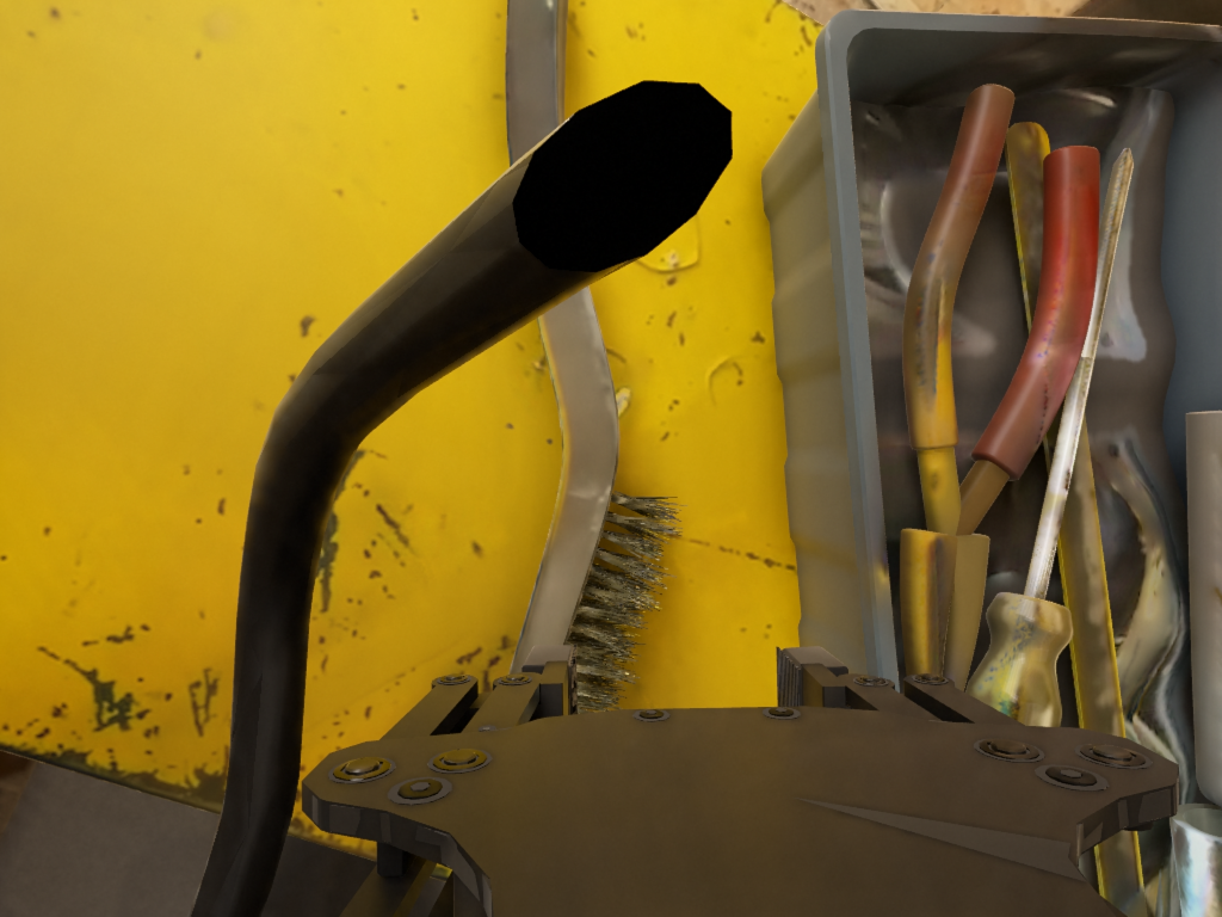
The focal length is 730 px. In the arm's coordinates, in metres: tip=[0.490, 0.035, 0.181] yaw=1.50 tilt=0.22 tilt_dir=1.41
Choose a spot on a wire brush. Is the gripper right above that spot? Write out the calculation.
Wire brush: at (587, 490)
Spot straight below the gripper: (583, 592)
Gap right in the image ≈ -0.002 m
Gap up in the image ≈ 0.036 m
Image right, in the arm's axes = (cos(yaw), sin(yaw)) = (cos(1.50), sin(1.50)) = (0.071, 0.997)
Image up, in the arm's axes = (-sin(yaw), cos(yaw)) = (-0.997, 0.071)
Move = gap right × image right + gap up × image up = -0.002 × (0.071, 0.997) + 0.036 × (-0.997, 0.071) = (-0.036, 0.001) m
New position = tip + move = (0.490, 0.035) + (-0.036, 0.001) = (0.454, 0.036) m
Length of the move = √((-0.036)² + 0.001²) = 0.036 m
Lined up (within 0.02 m)? 0.036 ≥ 0.02, so no
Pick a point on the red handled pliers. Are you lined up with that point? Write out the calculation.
Red handled pliers: at (934, 567)
Spot straight below the gripper: (583, 592)
Gap right in the image ≈ 0.101 m
Gap up in the image ≈ 0.013 m
Image right, in the arm's axes = (cos(yaw), sin(yaw)) = (cos(1.50), sin(1.50)) = (0.071, 0.997)
Image up, in the arm's axes = (-sin(yaw), cos(yaw)) = (-0.997, 0.071)
Move = gap right × image right + gap up × image up = 0.101 × (0.071, 0.997) + 0.013 × (-0.997, 0.071) = (-0.006, 0.102) m
New position = tip + move = (0.490, 0.035) + (-0.006, 0.102) = (0.484, 0.137) m
Length of the move = √((-0.006)² + 0.102²) = 0.102 m
Lined up (within 0.02 m)? 0.102 ≥ 0.02, so no
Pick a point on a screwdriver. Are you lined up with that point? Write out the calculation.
Screwdriver: at (1032, 626)
Spot straight below the gripper: (583, 592)
Gap right in the image ≈ 0.128 m
Gap up in the image ≈ -0.004 m
Image right, in the arm's axes = (cos(yaw), sin(yaw)) = (cos(1.50), sin(1.50)) = (0.071, 0.997)
Image up, in the arm's axes = (-sin(yaw), cos(yaw)) = (-0.997, 0.071)
Move = gap right × image right + gap up × image up = 0.128 × (0.071, 0.997) + (-0.004) × (-0.997, 0.071) = (0.013, 0.127) m
New position = tip + move = (0.490, 0.035) + (0.013, 0.127) = (0.503, 0.162) m
Length of the move = √(0.013² + 0.127²) = 0.128 m
Lined up (within 0.02 m)? 0.128 ≥ 0.02, so no
